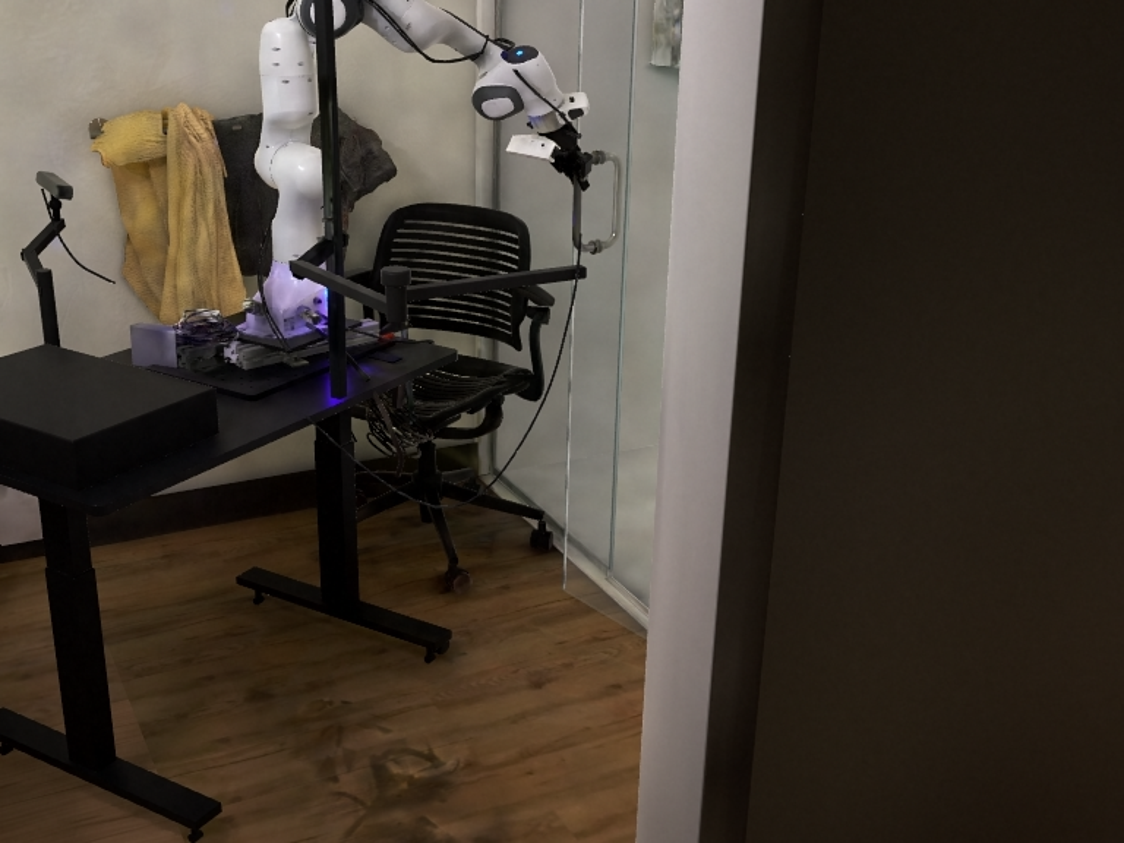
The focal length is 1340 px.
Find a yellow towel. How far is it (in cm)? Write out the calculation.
Pixel: (189, 185)
Edges: (124, 226), (226, 204)
Apparent size = sqrt((226 - 124)^2 + (226 - 204)^2) = 104 px
Actual size ≈ 26.7 cm
Distance from the camera = focal length * actual size / apparent size = 1340 * 26.7 / 104 = 344.0 cm
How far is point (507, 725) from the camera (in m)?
2.92
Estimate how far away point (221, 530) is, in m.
3.77
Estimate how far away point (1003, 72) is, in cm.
137.1
